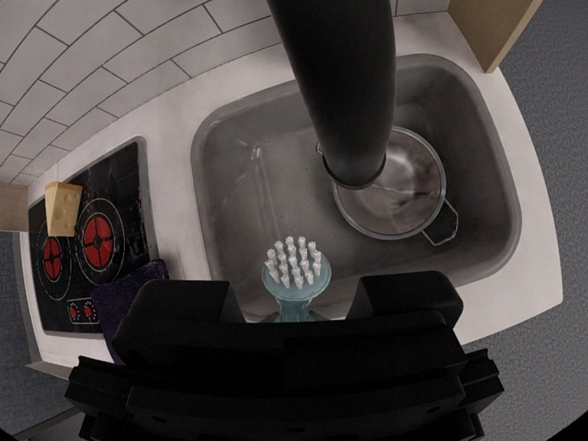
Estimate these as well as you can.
[request] Which one is closer to the lens, the light blue brush located at (283, 272) or the yellow cheese located at (62, 197), in this image? Answer in JSON.
[reply] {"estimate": "light blue brush"}
[request] The metal pan located at (391, 205) and the surface at (548, 53): which of them is farther from the lens? Answer in JSON.
[reply] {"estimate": "surface at (548, 53)"}
[request] Is the surface at (289, 217) nearer the camera than the surface at (489, 88), or is it the reverse? Answer in JSON.
[reply] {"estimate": "surface at (489, 88)"}
[request] Along the viewing direction, how far away is the surface at (513, 230), in centimeters? Answer in JSON.
[reply] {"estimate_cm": 15.7}
[request] How far back from the lens is the surface at (18, 207), in centimeters? Answer in JSON.
[reply] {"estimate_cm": 27.4}
[request] Based on this photo, what's the distance between the yellow cheese located at (62, 197) and the metal pan located at (391, 205), in centimeters? Answer in JSON.
[reply] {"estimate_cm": 33.8}
[request] The surface at (70, 112) is less than 14 cm from camera, true? Answer in JSON.
[reply] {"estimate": false}
